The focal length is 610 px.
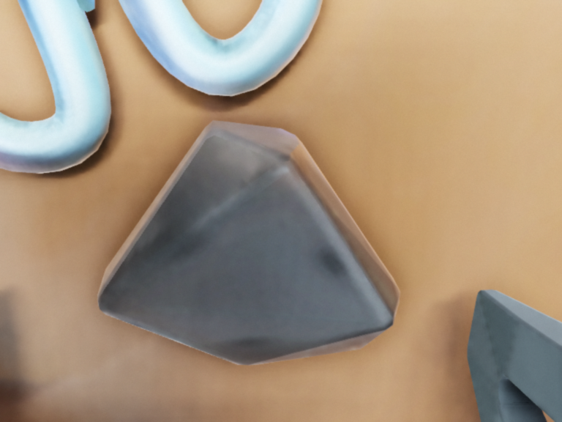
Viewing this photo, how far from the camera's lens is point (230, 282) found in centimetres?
9.8

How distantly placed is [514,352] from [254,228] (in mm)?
41

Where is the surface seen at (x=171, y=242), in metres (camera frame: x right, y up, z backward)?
(-0.017, -0.005, -0.097)

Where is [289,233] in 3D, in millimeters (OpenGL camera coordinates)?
(1, -3, -93)

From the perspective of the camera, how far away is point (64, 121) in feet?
0.315

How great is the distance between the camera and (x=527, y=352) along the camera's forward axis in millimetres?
81

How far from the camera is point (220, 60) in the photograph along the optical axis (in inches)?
3.65

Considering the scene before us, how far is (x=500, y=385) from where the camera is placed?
0.091 metres

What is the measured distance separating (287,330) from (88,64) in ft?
0.176

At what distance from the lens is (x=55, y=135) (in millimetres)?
97

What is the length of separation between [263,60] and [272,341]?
48 mm

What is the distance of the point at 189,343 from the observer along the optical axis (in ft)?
0.360

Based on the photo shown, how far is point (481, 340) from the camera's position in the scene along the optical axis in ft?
0.322
